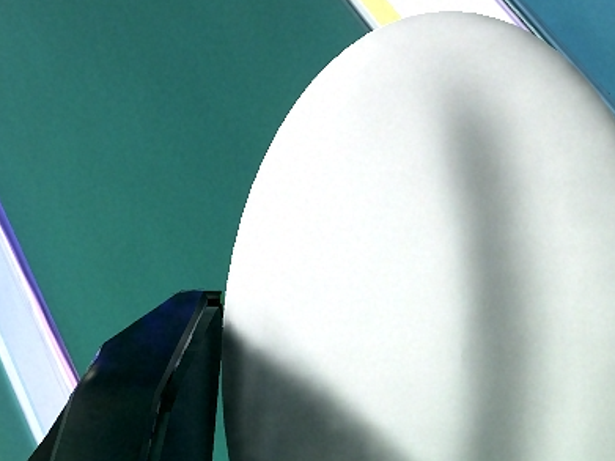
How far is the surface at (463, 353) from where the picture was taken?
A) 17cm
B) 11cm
B
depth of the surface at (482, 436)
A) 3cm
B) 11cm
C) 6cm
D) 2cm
B
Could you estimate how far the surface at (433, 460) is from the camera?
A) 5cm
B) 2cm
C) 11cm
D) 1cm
C
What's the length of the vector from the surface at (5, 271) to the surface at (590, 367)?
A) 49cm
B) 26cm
A
